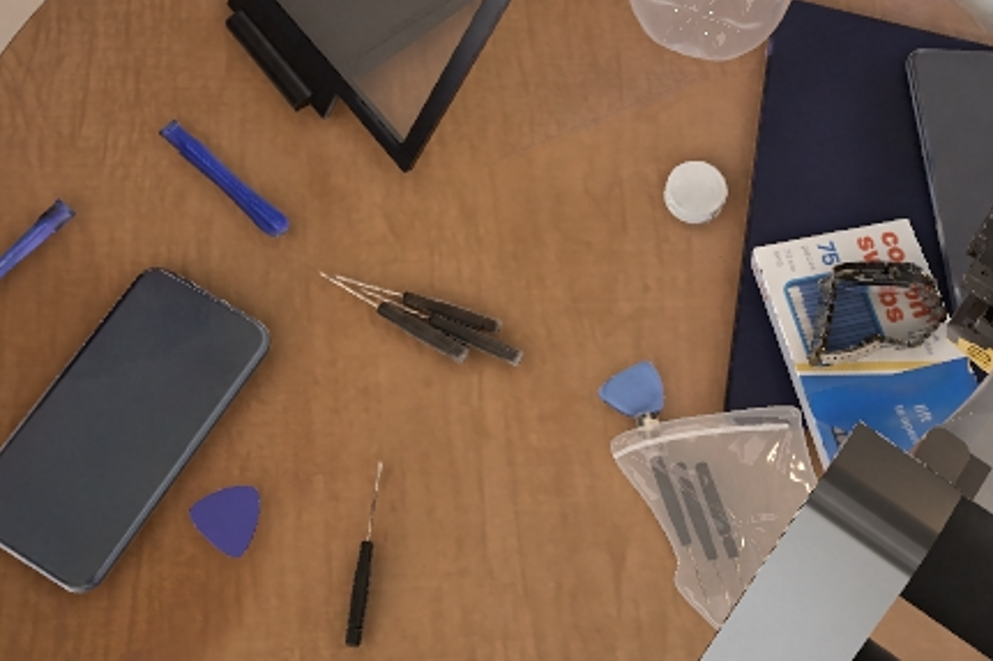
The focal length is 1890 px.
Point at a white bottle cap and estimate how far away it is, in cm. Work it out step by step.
Location: (701, 196)
Edges: (674, 170), (717, 214)
Size in the image = sqrt((717 - 674)**2 + (214 - 170)**2) = 62 px
True size ~ 3.1 cm
Distance from the camera = focal length * true size / size in the image = 1890 * 3.1 / 62 = 94.5 cm
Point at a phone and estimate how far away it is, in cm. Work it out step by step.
Location: (146, 346)
Edges: (18, 559), (211, 292)
Size in the image = sqrt((211 - 18)**2 + (559 - 292)**2) = 329 px
True size ~ 14.5 cm
Distance from the camera = focal length * true size / size in the image = 1890 * 14.5 / 329 = 83.3 cm
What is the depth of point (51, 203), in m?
0.904
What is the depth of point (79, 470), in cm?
83.3
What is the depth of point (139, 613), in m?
0.814
